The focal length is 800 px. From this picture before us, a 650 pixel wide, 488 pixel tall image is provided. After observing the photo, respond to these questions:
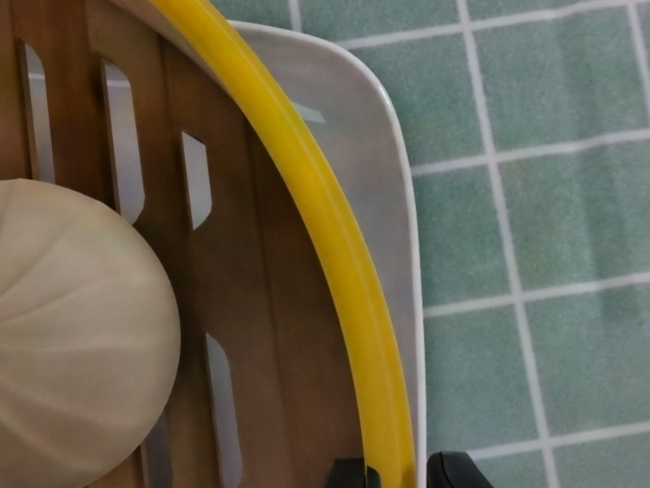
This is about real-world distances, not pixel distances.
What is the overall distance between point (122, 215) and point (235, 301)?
7.9 cm

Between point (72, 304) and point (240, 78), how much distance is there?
39 mm

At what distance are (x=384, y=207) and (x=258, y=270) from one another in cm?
6.0

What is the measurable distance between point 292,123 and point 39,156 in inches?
4.89

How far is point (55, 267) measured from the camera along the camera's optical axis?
0.115 meters

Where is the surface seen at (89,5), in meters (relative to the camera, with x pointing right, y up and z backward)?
(-0.046, 0.046, -0.157)

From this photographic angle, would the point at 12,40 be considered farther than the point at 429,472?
Yes

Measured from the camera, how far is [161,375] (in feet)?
0.414

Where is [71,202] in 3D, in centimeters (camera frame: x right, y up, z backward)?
(-3.9, 0.6, -12.6)

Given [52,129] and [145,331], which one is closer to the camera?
[145,331]

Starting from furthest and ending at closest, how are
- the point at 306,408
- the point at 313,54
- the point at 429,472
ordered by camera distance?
1. the point at 313,54
2. the point at 306,408
3. the point at 429,472

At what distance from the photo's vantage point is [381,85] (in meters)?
0.195

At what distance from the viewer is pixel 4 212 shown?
119 mm

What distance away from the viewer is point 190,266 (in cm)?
15.0

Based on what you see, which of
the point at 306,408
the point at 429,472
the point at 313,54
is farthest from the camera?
the point at 313,54

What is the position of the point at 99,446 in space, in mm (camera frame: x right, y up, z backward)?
(-33, -30, -120)

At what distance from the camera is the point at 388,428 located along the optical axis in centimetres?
10.6

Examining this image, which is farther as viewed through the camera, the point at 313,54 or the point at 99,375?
the point at 313,54

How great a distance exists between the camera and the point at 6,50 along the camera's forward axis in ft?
0.514

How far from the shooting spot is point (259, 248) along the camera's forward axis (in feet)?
0.491

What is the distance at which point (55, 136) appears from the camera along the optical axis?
15.4 cm

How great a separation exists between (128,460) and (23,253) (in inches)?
1.93

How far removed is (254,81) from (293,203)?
0.134 feet
